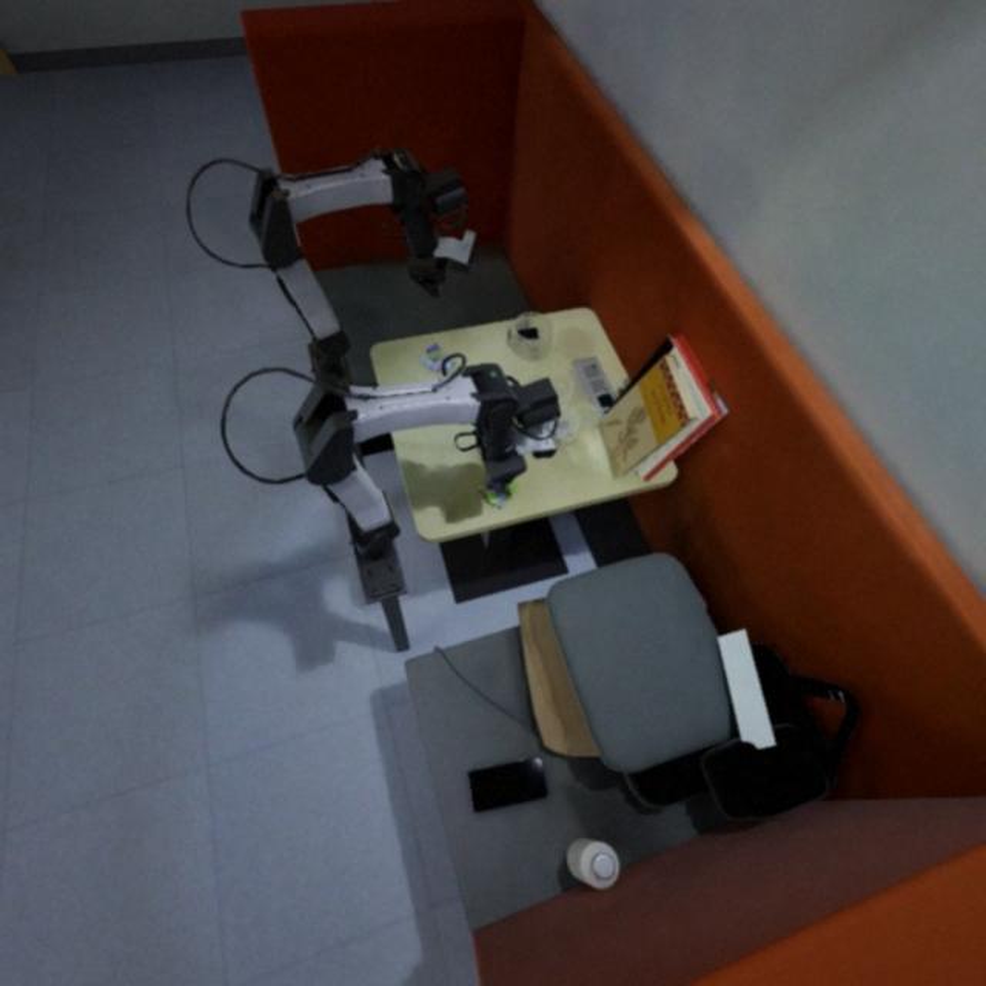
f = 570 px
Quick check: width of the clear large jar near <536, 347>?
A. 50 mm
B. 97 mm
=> B
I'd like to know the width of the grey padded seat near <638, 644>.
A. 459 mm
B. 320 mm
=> B
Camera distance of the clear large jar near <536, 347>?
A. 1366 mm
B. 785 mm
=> A
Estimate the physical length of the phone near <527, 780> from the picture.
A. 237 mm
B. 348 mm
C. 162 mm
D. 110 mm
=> C
